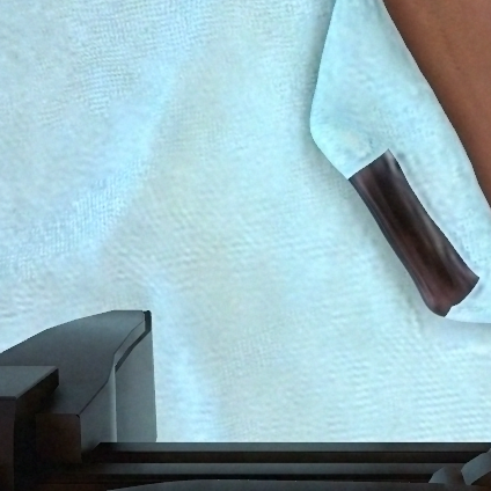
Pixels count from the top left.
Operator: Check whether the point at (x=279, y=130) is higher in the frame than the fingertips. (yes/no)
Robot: yes
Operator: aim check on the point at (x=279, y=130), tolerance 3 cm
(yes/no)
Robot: no
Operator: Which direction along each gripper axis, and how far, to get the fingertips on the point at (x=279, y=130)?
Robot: 1.5 cm left, then 4.2 cm up, then 10.7 cm forward
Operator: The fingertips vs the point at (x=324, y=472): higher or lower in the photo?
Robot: higher
